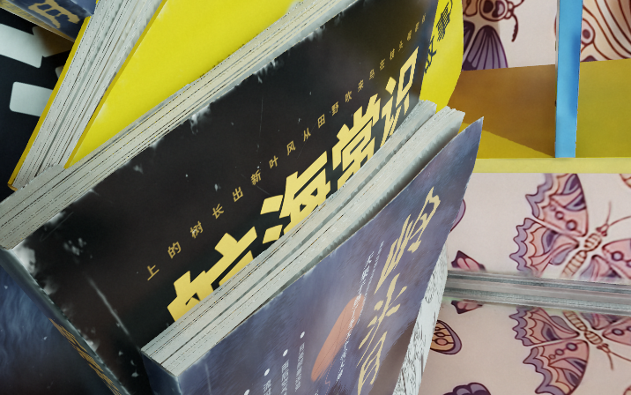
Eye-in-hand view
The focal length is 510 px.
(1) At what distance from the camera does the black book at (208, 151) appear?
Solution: 9.7cm
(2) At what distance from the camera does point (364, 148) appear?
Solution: 15.2cm
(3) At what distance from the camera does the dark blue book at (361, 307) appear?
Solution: 17.5cm
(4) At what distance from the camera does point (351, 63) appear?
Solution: 12.5cm
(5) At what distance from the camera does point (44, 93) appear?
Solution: 12.1cm
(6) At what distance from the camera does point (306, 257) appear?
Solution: 12.2cm
